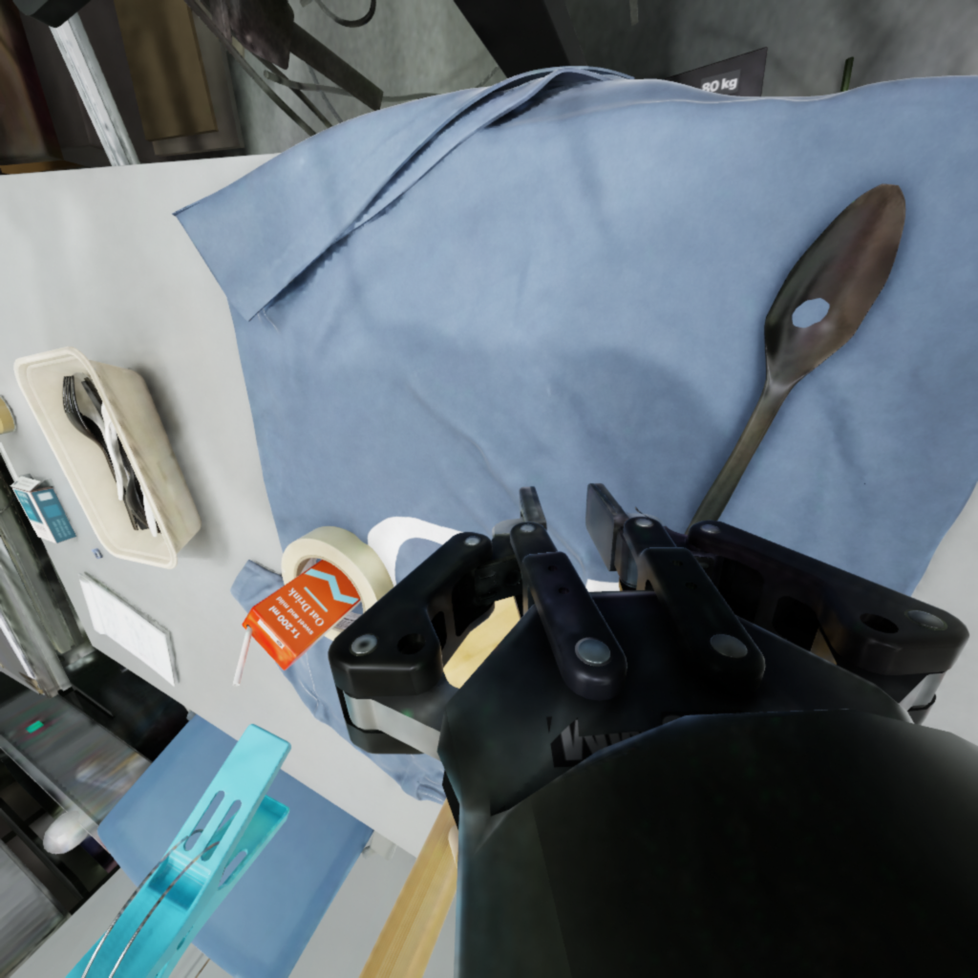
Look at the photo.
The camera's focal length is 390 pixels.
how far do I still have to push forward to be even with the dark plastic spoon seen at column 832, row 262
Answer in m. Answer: 0.020 m from the fingertips.
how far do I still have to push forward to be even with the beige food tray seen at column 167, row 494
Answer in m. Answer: 0.213 m from the fingertips.
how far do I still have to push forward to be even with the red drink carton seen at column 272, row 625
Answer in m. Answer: 0.074 m from the fingertips.
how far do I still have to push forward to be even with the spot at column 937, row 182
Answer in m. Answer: 0.012 m from the fingertips.
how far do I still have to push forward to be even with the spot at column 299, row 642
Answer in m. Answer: 0.072 m from the fingertips.
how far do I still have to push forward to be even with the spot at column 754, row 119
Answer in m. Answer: 0.037 m from the fingertips.
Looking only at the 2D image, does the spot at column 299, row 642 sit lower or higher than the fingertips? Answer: The spot at column 299, row 642 is lower in the 2D image.
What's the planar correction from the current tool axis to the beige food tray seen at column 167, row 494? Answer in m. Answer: Go 0.356 m to the left and 0.083 m down.
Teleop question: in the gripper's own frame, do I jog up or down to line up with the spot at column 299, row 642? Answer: For pointing at the spot at column 299, row 642, the required vertical shift in gripper coordinates is down.
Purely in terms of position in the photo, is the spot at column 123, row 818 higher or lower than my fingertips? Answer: In the photo, the spot at column 123, row 818 appears lower than the fingertips.
